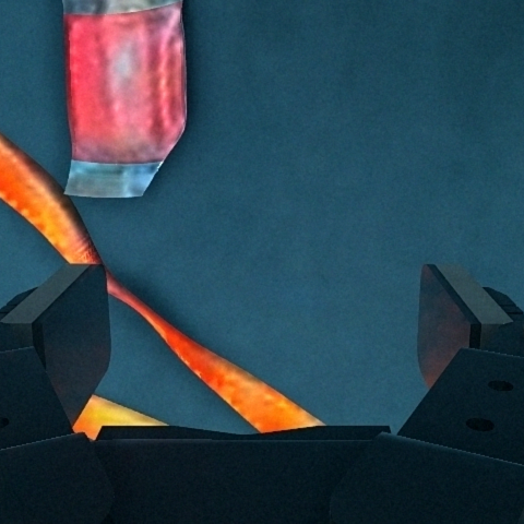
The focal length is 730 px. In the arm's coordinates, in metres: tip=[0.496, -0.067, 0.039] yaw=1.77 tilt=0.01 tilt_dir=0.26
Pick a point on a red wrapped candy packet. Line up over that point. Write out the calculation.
Red wrapped candy packet: at (104, 60)
Going straight down, the gripper lands at: (272, 207)
Error right in the image ≈ -0.050 m
Error up in the image ≈ 0.048 m
Image right, in the arm's axes = (cos(yaw), sin(yaw)) = (cos(1.77), sin(1.77)) = (-0.198, 0.980)
Image up, in the arm's axes = (-sin(yaw), cos(yaw)) = (-0.980, -0.198)
Move = error right × image right + error up × image up = -0.050 × (-0.198, 0.980) + 0.048 × (-0.980, -0.198) = (-0.037, -0.059) m
Target = tip + move = (0.496, -0.067) + (-0.037, -0.059) = (0.459, -0.126) m
Distance to move = √((-0.037)² + (-0.059)²) = 0.070 m
Lined up already (within 0.02 m)? 0.070 ≥ 0.02, so no
